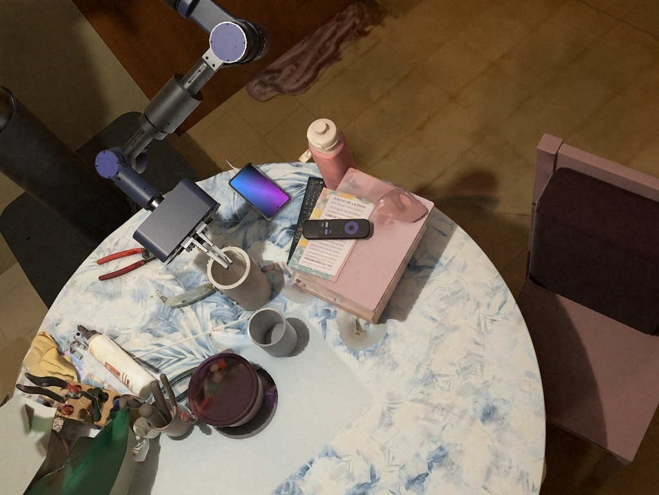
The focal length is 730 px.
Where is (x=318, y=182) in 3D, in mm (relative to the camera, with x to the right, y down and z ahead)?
(-26, -151, 1691)

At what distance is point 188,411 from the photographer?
5.062 feet

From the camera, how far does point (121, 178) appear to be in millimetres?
1436

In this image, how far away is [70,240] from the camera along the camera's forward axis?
2178 millimetres

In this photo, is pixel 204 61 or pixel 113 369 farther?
pixel 113 369

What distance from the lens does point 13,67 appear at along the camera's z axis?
2109mm

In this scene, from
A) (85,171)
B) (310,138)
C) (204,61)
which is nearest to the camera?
(204,61)

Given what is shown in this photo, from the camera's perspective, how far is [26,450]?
1431 millimetres

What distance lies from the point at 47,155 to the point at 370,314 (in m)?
0.88

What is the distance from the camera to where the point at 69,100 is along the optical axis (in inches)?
91.27

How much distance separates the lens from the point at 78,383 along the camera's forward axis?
5.123 feet

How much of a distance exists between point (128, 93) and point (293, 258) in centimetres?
123.5

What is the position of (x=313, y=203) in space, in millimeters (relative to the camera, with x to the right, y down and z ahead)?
(-37, -101, 1673)

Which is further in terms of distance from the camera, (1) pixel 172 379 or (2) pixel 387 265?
(1) pixel 172 379

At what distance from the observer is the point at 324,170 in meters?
1.56

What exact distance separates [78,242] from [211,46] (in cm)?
101.8

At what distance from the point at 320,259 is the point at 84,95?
124.8 centimetres
